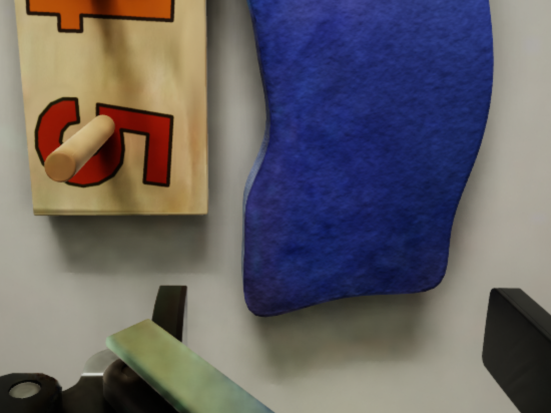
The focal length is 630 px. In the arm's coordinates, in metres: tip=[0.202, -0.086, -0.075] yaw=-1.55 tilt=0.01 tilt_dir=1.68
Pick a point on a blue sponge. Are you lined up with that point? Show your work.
Blue sponge: pixel (412, 70)
Where the gripper would land: (316, 271)
Offset right in the image ≈ 0.023 m
Offset up in the image ≈ 0.060 m
Image right, in the arm's axes = (cos(yaw), sin(yaw)) = (cos(-1.55), sin(-1.55)) = (0.021, -1.000)
Image up, in the arm's axes = (-sin(yaw), cos(yaw)) = (1.000, 0.021)
Move = offset right × image right + offset up × image up = 0.023 × (0.021, -1.000) + 0.060 × (1.000, 0.021) = (0.060, -0.022) m
Goal = tip + move = (0.202, -0.086) + (0.060, -0.022) = (0.262, -0.108) m
Length of the move = √(0.060² + (-0.022)²) = 0.064 m
Lined up (within 0.02 m)? 0.064 ≥ 0.02, so no
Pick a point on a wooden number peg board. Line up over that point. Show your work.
Wooden number peg board: pixel (121, 72)
Where the gripper would land: (316, 271)
Offset right in the image ≈ -0.058 m
Offset up in the image ≈ 0.057 m
Image right, in the arm's axes = (cos(yaw), sin(yaw)) = (cos(-1.55), sin(-1.55)) = (0.021, -1.000)
Image up, in the arm's axes = (-sin(yaw), cos(yaw)) = (1.000, 0.021)
Move = offset right × image right + offset up × image up = -0.058 × (0.021, -1.000) + 0.057 × (1.000, 0.021) = (0.056, 0.059) m
Goal = tip + move = (0.202, -0.086) + (0.056, 0.059) = (0.258, -0.027) m
Length of the move = √(0.056² + 0.059²) = 0.081 m
Already lined up (within 0.02 m)? 0.081 ≥ 0.02, so no
